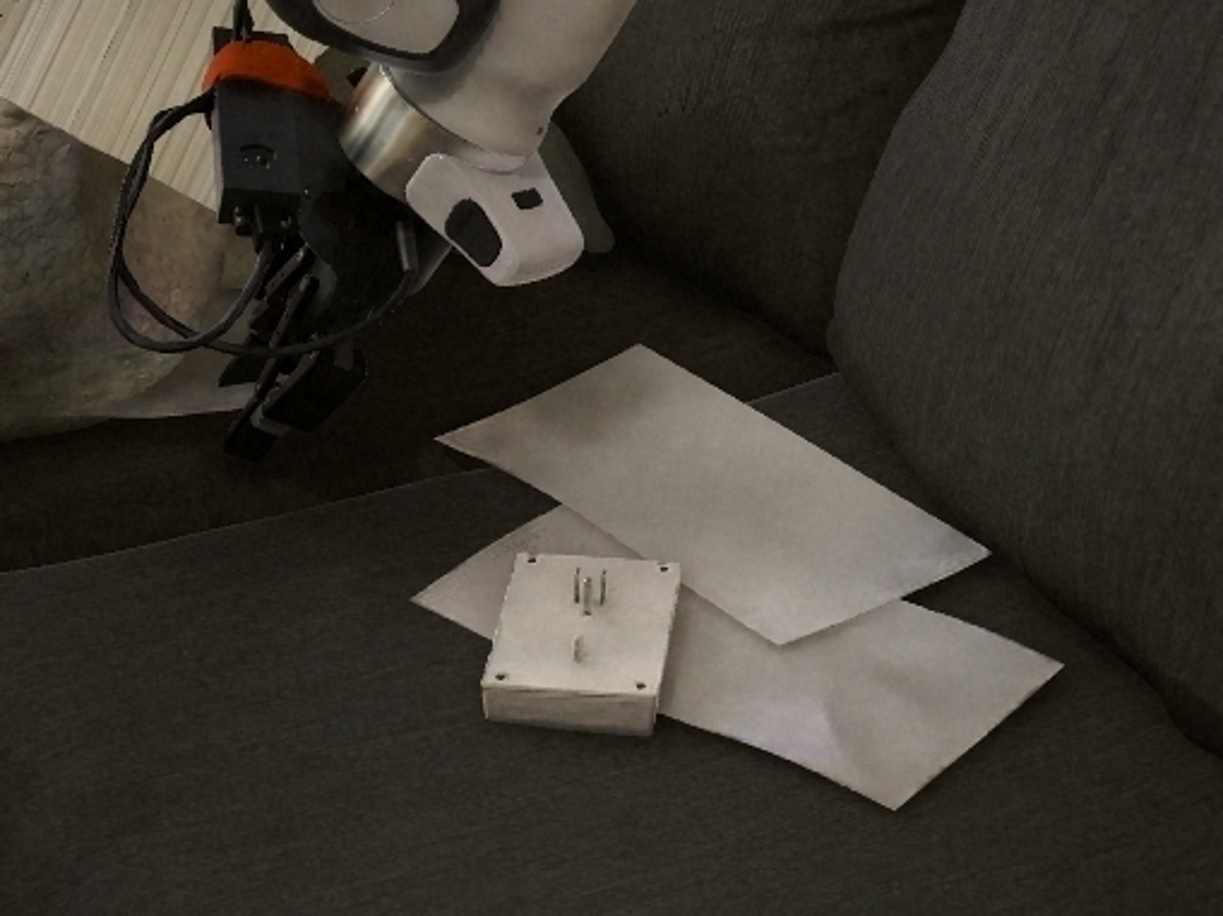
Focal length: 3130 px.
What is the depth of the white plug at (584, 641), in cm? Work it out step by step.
Actual size ≈ 8.2 cm
Edges: (495, 630), (667, 652)
Size in the image = √((667 - 495)² + (652 - 630)²) = 173 px
Depth = focal length × actual size / size in the image = 3130 × 8.2 / 173 = 148.4 cm
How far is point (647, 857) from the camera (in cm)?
134.9
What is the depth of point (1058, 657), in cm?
151.9
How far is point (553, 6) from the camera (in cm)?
143.0
